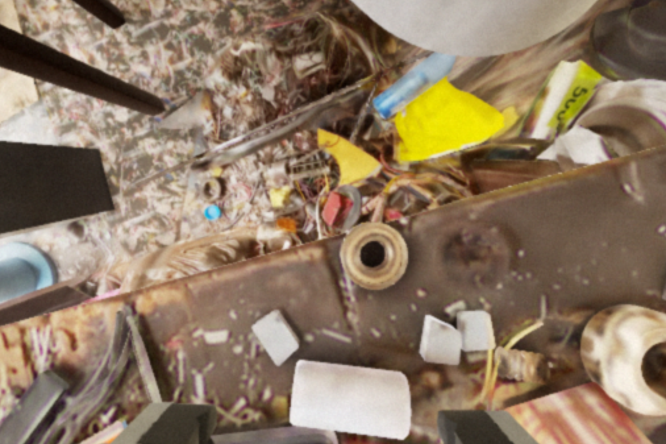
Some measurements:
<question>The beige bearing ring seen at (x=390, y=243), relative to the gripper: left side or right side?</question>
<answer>right</answer>
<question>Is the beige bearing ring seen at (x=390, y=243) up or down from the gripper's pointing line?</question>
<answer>up</answer>
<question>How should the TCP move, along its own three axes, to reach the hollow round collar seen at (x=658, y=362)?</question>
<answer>right by 16.9 cm, down by 2.0 cm and forward by 9.8 cm</answer>
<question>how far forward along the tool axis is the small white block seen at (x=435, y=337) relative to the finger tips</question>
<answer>9.5 cm</answer>
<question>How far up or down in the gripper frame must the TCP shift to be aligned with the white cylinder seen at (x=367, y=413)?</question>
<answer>down by 3.6 cm</answer>
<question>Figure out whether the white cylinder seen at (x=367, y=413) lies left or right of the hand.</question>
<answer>right</answer>
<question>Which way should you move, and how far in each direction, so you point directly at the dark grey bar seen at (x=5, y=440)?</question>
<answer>left by 17.7 cm and down by 6.8 cm</answer>
